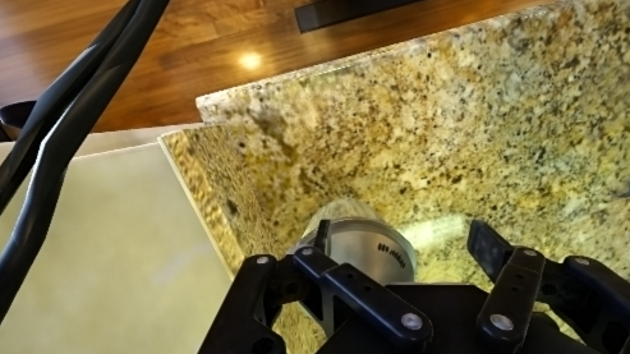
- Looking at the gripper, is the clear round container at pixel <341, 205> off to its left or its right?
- Left.
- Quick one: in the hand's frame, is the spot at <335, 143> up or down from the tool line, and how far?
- Up by 1.1 inches.
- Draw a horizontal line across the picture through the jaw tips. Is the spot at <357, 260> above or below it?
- Below.
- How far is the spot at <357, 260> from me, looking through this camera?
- 9.1 inches.
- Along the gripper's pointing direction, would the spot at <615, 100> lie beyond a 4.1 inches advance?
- Yes.
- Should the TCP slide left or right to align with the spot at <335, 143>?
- Left.
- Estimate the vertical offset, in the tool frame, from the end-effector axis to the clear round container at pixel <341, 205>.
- Down by 1.6 inches.
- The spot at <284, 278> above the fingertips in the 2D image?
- No.
